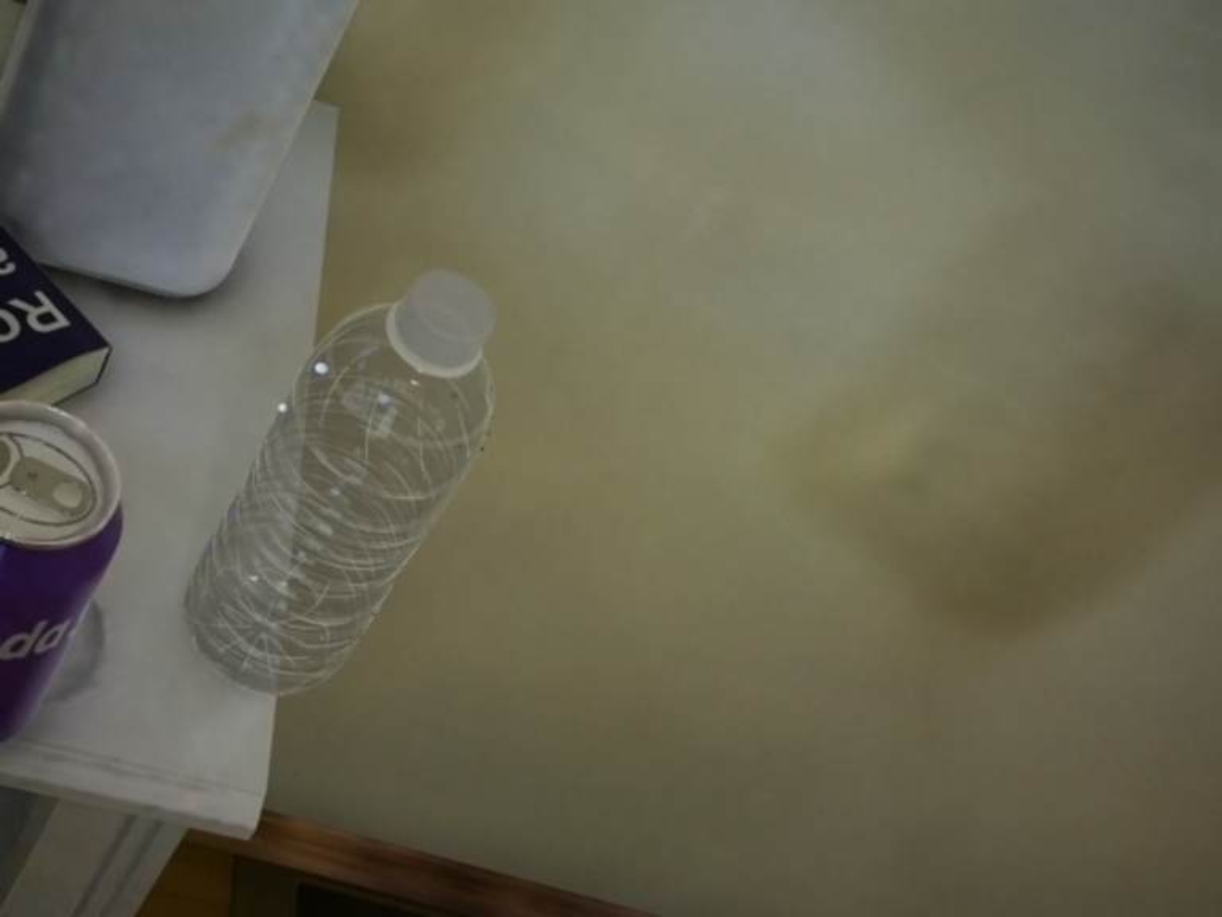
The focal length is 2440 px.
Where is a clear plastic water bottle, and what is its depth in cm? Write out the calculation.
Position in the image: (368, 421)
Edge pixels: (257, 455), (413, 553)
Size in pixels = √((413 − 257)² + (553 − 455)²) = 184 px
Physical size ≈ 6.1 cm
Distance from the camera = focal length × physical size ÷ size in pixels = 2440 × 6.1 ÷ 184 = 80.9 cm
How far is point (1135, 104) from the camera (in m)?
1.12
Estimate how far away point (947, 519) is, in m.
1.35
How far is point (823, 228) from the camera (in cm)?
118.7
